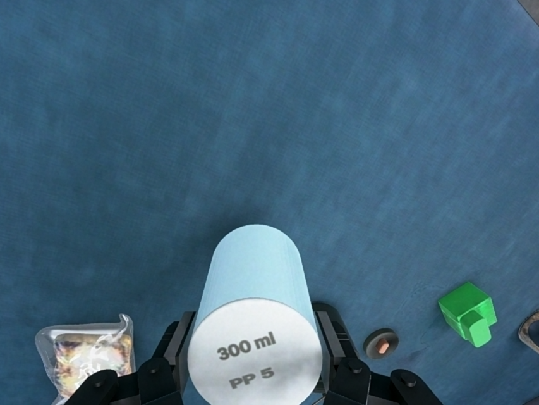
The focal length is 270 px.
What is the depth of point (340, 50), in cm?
25.1
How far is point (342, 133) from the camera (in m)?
0.282
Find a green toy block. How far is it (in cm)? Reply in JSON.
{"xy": [469, 317], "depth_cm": 37.7}
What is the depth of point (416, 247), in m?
0.365
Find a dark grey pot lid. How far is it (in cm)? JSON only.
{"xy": [372, 348], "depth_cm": 42.2}
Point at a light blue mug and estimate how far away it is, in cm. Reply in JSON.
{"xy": [241, 349], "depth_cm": 12.2}
